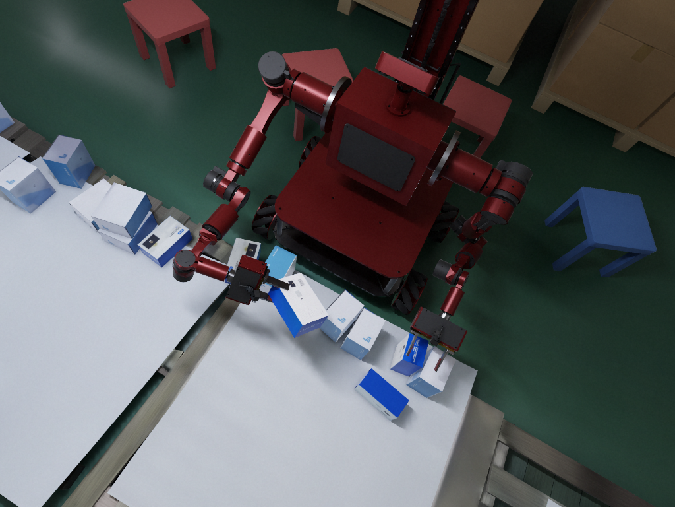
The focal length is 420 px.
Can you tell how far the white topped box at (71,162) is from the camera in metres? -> around 1.57 meters
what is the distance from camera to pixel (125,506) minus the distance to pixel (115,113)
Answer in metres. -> around -0.74 meters
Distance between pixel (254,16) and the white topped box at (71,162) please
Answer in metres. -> around 1.44 meters
